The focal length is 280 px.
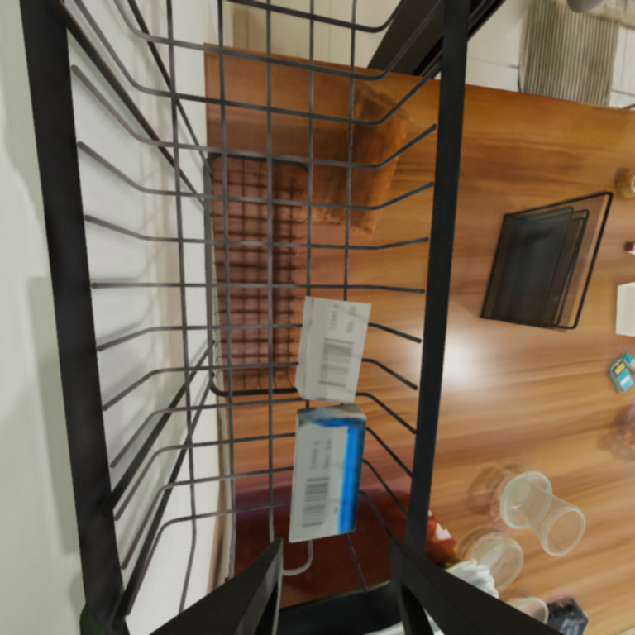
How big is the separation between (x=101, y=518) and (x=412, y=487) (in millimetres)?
123

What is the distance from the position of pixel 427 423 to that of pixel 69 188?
14.9 centimetres

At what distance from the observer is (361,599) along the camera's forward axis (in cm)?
13.1

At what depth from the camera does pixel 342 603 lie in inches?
5.08

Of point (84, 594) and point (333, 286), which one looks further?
point (333, 286)

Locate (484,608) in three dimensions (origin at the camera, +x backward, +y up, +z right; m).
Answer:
(-0.068, -0.071, 0.041)

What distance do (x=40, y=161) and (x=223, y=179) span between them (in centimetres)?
7.1

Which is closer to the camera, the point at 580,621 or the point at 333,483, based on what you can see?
the point at 333,483

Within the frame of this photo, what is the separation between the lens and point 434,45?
519 mm

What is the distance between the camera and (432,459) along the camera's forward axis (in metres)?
0.11

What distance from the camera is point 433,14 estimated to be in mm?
105

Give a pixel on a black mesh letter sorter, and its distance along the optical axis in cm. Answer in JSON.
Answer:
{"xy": [539, 257], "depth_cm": 39.5}

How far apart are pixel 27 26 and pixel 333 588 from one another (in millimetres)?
504

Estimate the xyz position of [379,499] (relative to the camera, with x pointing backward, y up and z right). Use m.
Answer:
(-0.484, -0.316, 0.108)

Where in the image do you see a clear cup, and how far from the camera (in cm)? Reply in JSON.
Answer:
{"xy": [555, 537], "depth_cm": 49.3}

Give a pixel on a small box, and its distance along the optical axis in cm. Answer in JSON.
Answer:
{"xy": [331, 492], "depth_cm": 15.2}

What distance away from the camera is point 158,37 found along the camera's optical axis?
11.9 centimetres

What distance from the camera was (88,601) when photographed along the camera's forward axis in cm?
9.0

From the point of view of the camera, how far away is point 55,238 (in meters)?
0.08

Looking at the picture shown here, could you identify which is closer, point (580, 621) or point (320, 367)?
point (320, 367)
